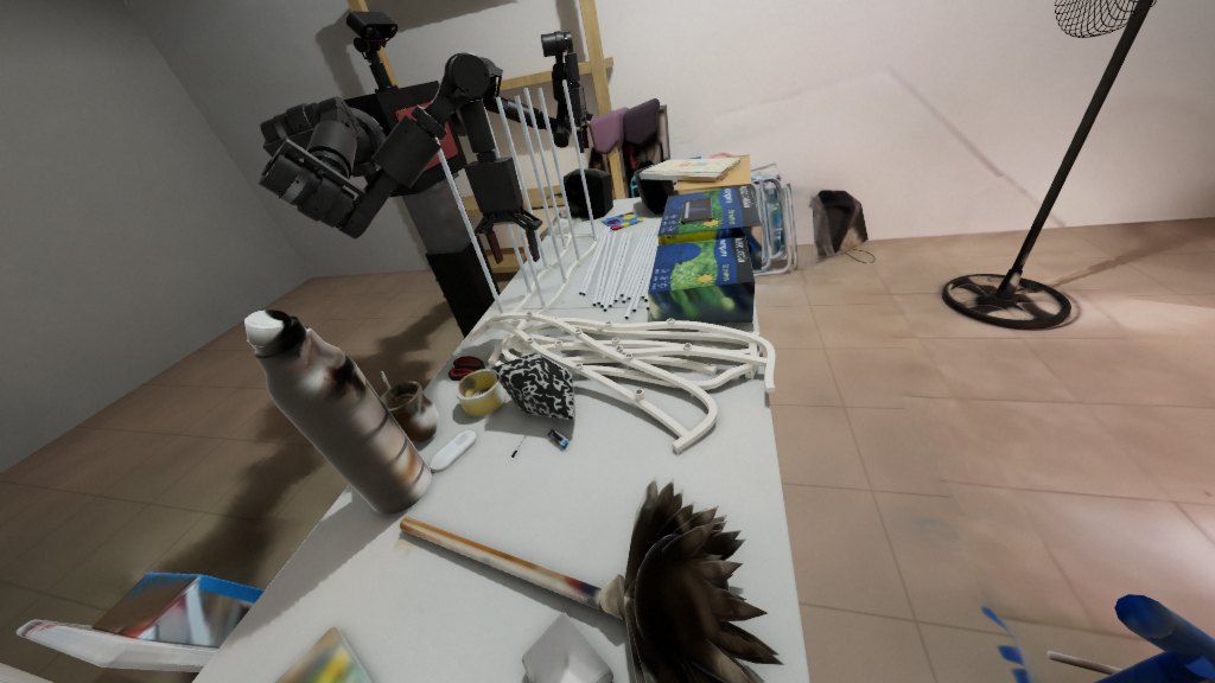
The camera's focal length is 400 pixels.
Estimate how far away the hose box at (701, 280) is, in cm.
88.0
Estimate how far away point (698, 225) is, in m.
1.082
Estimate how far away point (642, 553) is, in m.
0.500
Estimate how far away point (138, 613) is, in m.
0.642
